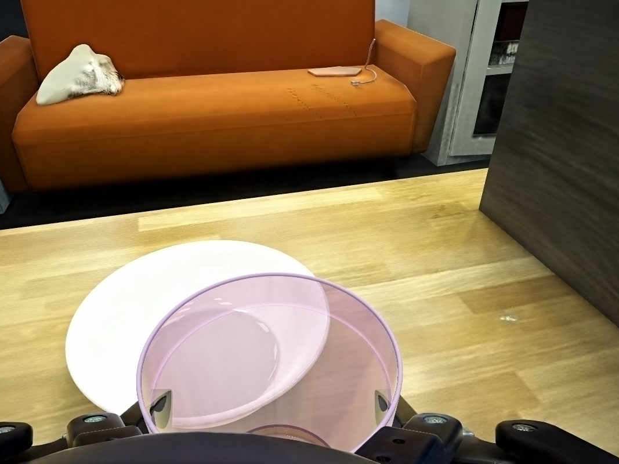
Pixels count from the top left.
**Question:** Quick one: the white crumpled cloth at <74, 84> or pixel <545, 49>, which is farther out from the camera?
Options: pixel <545, 49> | the white crumpled cloth at <74, 84>
**Answer:** the white crumpled cloth at <74, 84>

**Question:** Give me the direct distance from pixel <604, 403> to the white crumpled cloth at <74, 84>.
Options: 198 centimetres | 111 centimetres
**Answer:** 198 centimetres

**Question:** Depth estimate for pixel <604, 403>, please.
Options: 14 centimetres | 7 centimetres | 29 centimetres | 4 centimetres
**Answer:** 29 centimetres

**Question:** What depth does the camera see pixel <414, 437> at?
Options: 9 centimetres | 16 centimetres
**Answer:** 9 centimetres

